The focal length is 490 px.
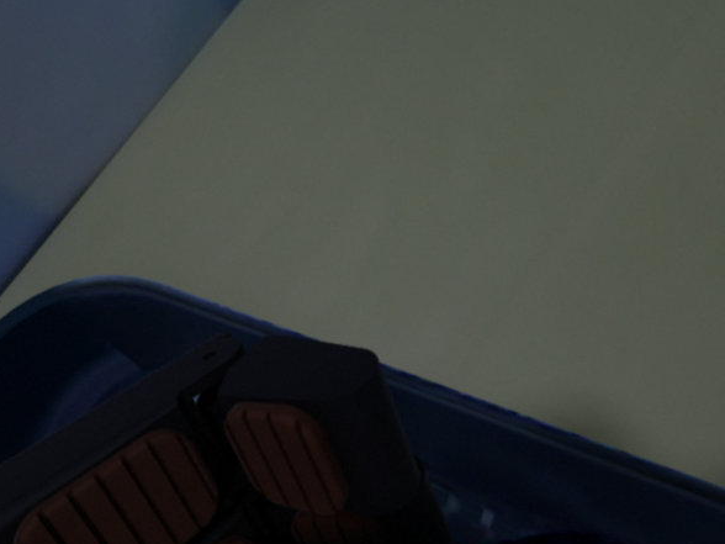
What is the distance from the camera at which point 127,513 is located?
6.1 centimetres

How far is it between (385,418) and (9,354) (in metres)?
0.135

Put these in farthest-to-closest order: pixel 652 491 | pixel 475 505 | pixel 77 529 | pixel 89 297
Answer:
1. pixel 475 505
2. pixel 89 297
3. pixel 652 491
4. pixel 77 529

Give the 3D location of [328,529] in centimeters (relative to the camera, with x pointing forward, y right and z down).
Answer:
(7.3, -0.5, 4.0)

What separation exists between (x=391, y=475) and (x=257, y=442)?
18mm

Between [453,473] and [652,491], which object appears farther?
[453,473]

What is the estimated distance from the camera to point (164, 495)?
0.064 m

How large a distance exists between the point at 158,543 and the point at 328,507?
0.083ft

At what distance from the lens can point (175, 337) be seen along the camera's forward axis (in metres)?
0.159

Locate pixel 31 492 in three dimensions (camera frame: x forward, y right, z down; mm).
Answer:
(56, -43, 29)

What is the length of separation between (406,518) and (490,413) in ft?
0.153

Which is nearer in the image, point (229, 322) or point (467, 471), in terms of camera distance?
point (229, 322)

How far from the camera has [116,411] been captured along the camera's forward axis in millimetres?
69

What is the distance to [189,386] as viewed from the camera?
0.070m

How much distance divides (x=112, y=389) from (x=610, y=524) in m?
0.171

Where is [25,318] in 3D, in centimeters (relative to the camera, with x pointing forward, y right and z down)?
(13.4, -10.1, 1.5)

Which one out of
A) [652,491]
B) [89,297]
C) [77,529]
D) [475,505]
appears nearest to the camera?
[77,529]

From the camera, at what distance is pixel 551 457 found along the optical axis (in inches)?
4.60

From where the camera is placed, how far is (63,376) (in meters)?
0.159

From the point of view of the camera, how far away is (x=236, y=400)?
0.065 m

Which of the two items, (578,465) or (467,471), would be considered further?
(467,471)

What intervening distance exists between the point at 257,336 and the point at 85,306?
0.059 metres

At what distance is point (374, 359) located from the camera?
6.3 cm
